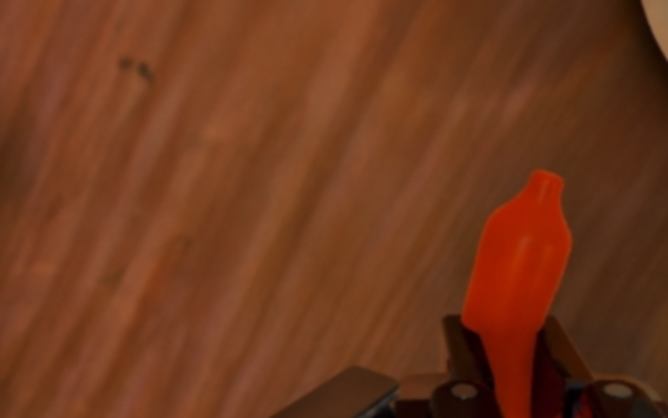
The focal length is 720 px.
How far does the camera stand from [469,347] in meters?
0.145

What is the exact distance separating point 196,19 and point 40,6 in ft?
0.139

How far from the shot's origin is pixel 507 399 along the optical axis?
0.505 feet

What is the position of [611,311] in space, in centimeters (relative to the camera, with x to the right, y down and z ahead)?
(8.9, 3.3, 22.4)

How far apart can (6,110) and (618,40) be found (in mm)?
176

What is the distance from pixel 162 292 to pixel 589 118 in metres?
0.140

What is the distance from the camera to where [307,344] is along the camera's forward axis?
229 millimetres

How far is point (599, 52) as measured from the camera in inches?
8.16

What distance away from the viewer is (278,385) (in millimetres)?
233

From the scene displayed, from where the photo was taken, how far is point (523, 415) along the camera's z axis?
15.6 centimetres

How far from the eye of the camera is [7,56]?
0.697 ft

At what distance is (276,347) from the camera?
9.04 inches

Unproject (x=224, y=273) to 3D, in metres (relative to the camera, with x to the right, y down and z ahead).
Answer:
(-0.033, 0.020, 0.225)

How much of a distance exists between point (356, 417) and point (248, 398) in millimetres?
132

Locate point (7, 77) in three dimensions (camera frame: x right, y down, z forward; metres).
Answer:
(-0.091, -0.036, 0.214)

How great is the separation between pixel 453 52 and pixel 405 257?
0.062 m

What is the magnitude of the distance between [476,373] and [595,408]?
25mm

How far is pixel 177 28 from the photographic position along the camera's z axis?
209 millimetres
